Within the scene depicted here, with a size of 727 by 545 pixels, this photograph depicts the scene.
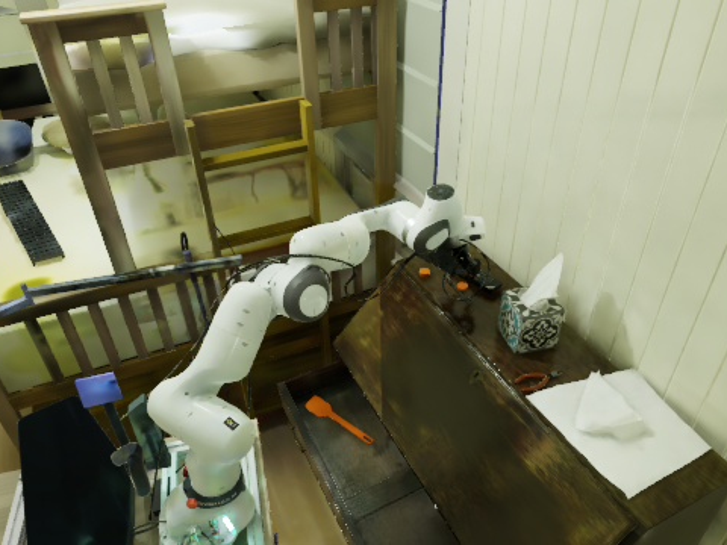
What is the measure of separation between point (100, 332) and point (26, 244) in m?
0.54

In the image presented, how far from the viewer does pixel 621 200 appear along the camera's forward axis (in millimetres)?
1311

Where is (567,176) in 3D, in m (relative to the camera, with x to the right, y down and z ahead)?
(0.511, -0.241, 1.447)

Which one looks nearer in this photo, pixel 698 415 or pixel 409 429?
pixel 698 415

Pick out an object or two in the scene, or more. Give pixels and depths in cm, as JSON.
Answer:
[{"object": "white paper", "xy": [658, 447], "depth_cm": 125.1}, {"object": "dark brown wooden furniture", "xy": [536, 495], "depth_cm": 126.3}, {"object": "spatula", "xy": [317, 404], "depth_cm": 184.2}, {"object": "keyboard", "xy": [37, 242], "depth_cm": 230.4}, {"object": "patterned tissue box", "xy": [530, 315], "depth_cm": 141.5}, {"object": "crumpled white tissue", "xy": [599, 404], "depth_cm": 132.7}]

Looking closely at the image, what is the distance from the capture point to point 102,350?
7.193ft

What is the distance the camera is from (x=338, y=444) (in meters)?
1.73

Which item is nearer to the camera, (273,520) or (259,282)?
(259,282)

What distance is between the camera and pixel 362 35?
1.95m

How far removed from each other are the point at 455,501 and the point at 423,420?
0.23 meters

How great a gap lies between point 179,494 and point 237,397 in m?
1.23

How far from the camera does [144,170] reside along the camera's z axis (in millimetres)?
2932

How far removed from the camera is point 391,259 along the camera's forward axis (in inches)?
97.37

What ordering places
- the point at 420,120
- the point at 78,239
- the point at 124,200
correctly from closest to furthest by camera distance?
the point at 420,120
the point at 78,239
the point at 124,200

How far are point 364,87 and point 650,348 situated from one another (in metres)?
1.23

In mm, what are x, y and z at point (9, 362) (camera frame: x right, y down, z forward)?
(-1258, 321, 2063)

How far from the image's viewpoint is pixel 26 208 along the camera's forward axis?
2.44 metres

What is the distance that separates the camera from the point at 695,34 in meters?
1.04
